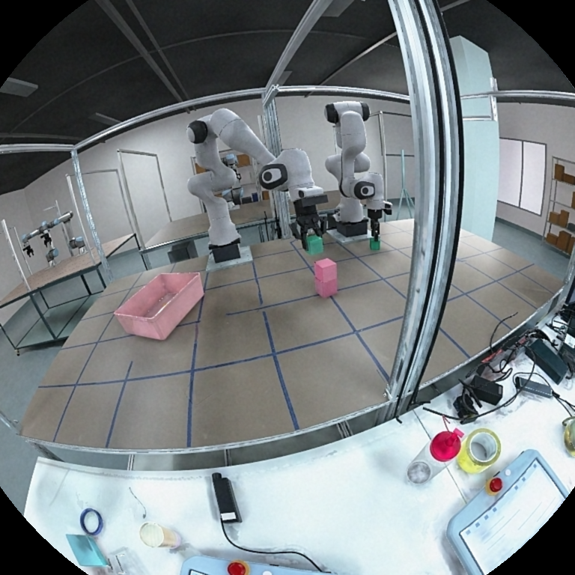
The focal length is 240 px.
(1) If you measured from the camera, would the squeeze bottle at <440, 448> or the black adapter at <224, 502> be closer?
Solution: Comparing the squeeze bottle at <440, 448> and the black adapter at <224, 502>, the smaller distance from the camera belongs to the squeeze bottle.
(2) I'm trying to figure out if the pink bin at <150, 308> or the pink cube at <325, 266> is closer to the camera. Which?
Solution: Of the pink bin at <150, 308> and the pink cube at <325, 266>, the shallower in depth is the pink cube.
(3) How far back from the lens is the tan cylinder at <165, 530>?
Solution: By my estimate, the tan cylinder at <165, 530> is 246 millimetres from the camera.
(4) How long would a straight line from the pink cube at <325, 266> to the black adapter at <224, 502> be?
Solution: Between the pink cube at <325, 266> and the black adapter at <224, 502>, the distance is 731 millimetres.
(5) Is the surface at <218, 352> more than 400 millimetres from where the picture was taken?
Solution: Yes.
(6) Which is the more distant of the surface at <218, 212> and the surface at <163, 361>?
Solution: Comparing the surface at <163, 361> and the surface at <218, 212>, the more distant object is the surface at <218, 212>.
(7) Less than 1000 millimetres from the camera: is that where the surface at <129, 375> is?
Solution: Yes.
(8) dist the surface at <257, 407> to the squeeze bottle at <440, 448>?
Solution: The distance from the surface at <257, 407> to the squeeze bottle at <440, 448> is 386 millimetres.
